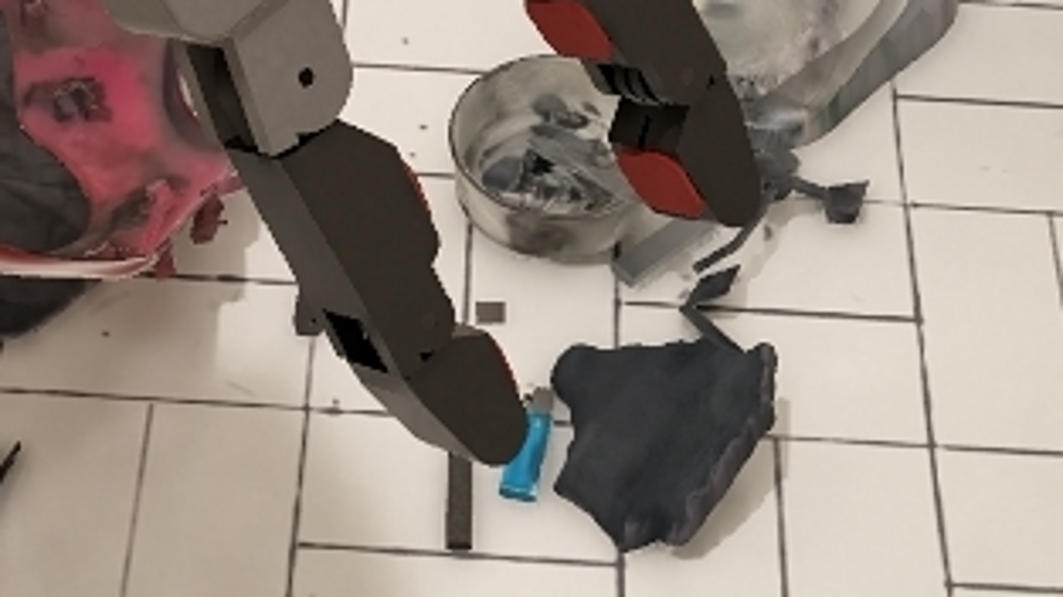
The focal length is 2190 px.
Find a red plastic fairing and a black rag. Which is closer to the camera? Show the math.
Red plastic fairing: at (73, 89), depth ≈ 150.7 cm
Black rag: at (660, 469), depth ≈ 134.2 cm
Depths: 134.2 < 150.7
Answer: black rag
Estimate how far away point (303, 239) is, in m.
0.70
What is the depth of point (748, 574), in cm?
133.0
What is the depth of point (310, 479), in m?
1.36
